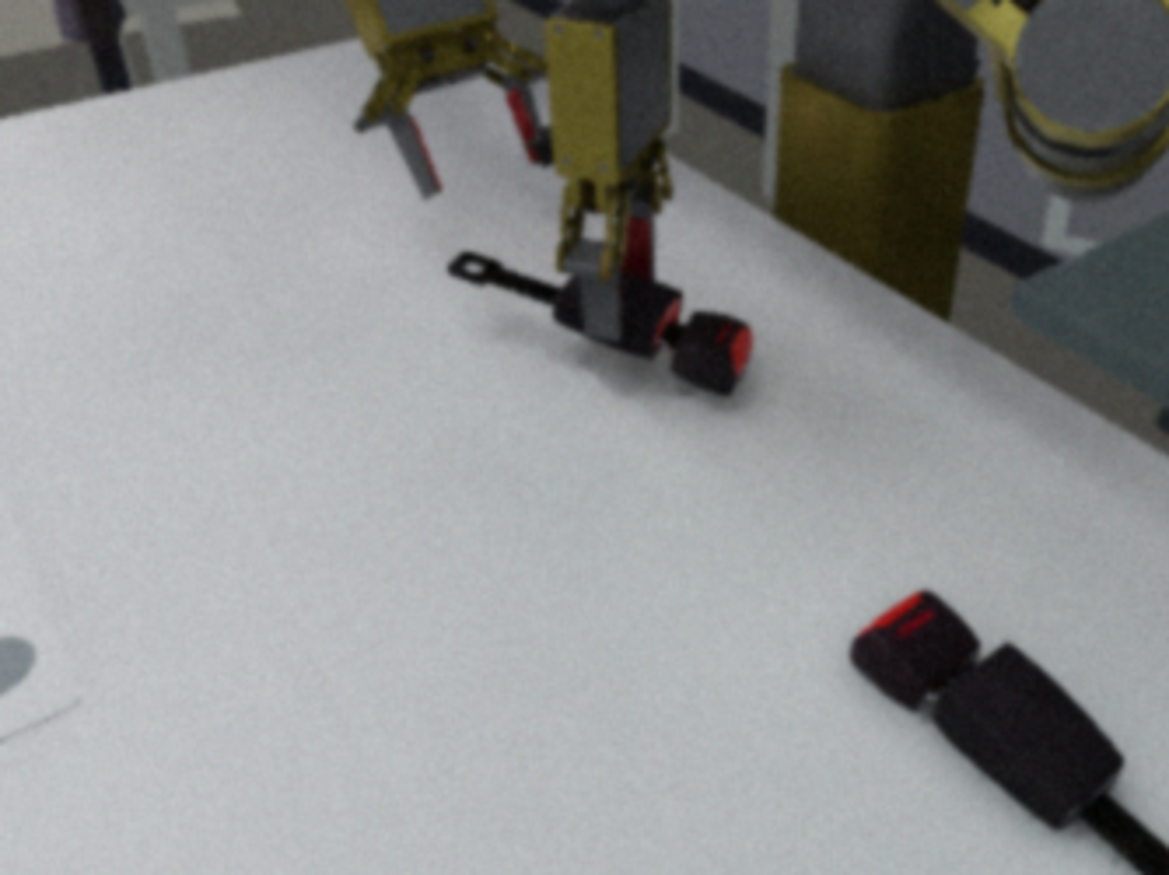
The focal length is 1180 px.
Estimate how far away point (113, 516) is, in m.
0.679
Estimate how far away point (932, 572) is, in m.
0.651
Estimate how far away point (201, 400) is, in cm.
77.0
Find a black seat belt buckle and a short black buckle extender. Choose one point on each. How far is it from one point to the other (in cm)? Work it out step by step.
Black seat belt buckle: at (1023, 754), depth ≈ 52.1 cm
Short black buckle extender: at (904, 645), depth ≈ 57.0 cm
Difference in the image plane ≈ 5.6 cm
Depth difference = 57.0 - 52.1 = 4.9 cm
Distance = sqrt(difference in the image plane^2 + depth difference^2) = sqrt(5.6^2 + 4.9^2) = 7.4 cm
